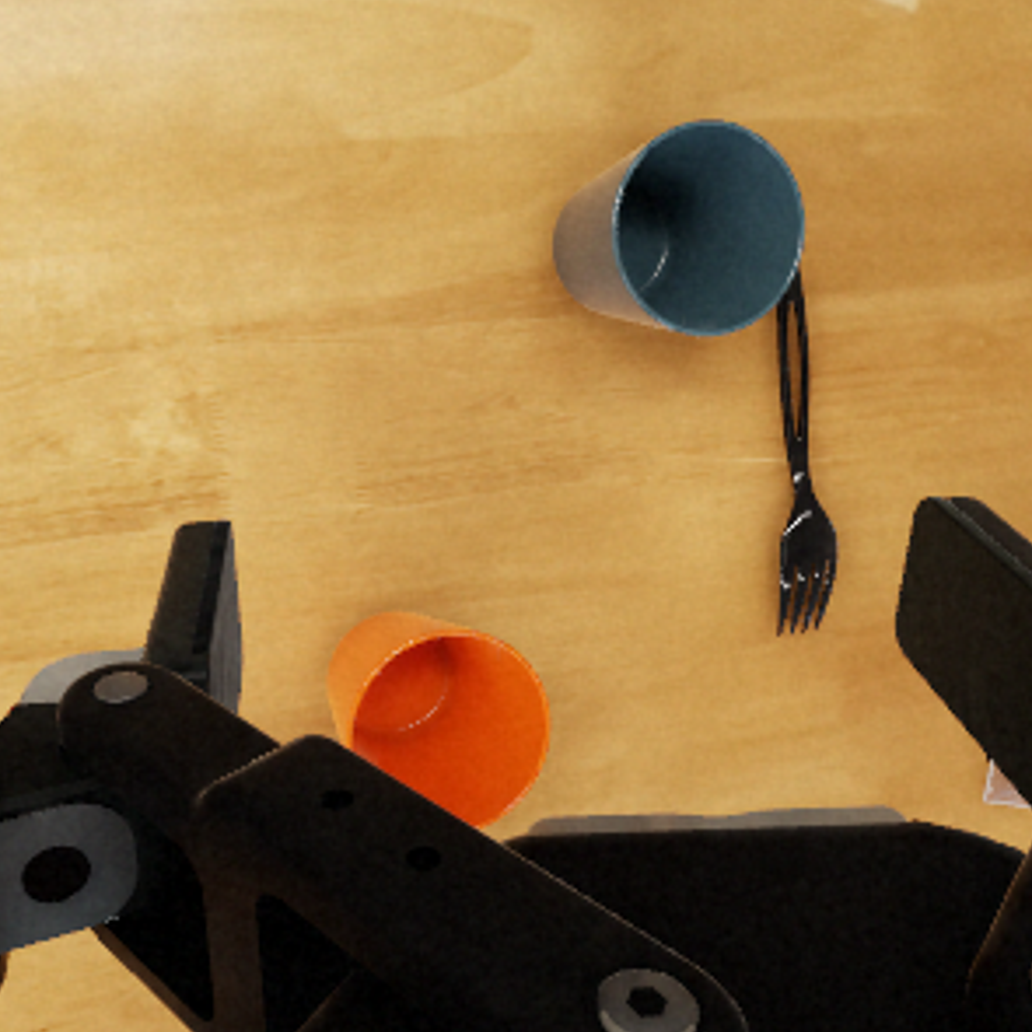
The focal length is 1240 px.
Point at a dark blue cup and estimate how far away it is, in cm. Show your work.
Position in the image: (725, 225)
Opposite edges: (588, 307), (791, 171)
Apparent size = sqrt((791 - 588)^2 + (307 - 171)^2) = 244 px
Actual size: about 9.0 cm
Distance = focal length * actual size / apparent size = 1240 * 9.0 / 244 = 45.7 cm
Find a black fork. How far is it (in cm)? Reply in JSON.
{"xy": [816, 543], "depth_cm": 54.5}
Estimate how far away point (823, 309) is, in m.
0.551
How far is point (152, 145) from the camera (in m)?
0.478
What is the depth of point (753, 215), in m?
0.475
